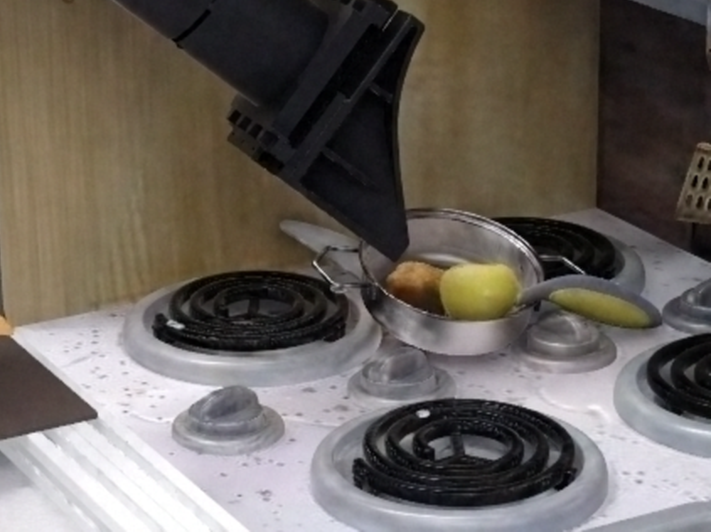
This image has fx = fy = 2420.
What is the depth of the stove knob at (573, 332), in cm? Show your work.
Actual span ~ 3.6 cm
Endpoints: (527, 332), (599, 332)
Span in the image = 599 - 527 = 72 px
Depth = focal length * actual span / span in the image = 2420 * 3.6 / 72 = 121.0 cm
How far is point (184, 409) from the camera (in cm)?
118.1
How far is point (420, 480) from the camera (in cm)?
105.6
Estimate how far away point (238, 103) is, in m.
1.199
